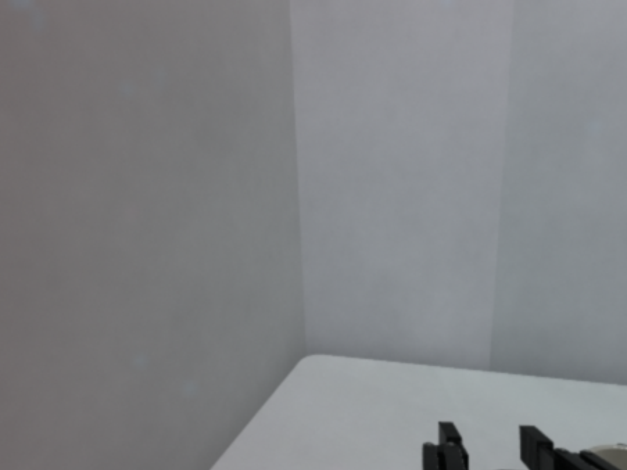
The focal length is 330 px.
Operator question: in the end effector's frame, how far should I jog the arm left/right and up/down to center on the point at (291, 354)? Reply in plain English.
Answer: Aligning the claw with the point at (291, 354) in the end effector's frame takes 185 millimeters to the left and 17 millimeters down.
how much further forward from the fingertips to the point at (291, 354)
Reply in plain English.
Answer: Close to 309 millimeters.
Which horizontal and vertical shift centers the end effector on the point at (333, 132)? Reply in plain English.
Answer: Translate 117 millimeters to the left and 309 millimeters up.
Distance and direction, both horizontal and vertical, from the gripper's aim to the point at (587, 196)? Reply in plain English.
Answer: 206 millimeters to the right and 198 millimeters up should do it.
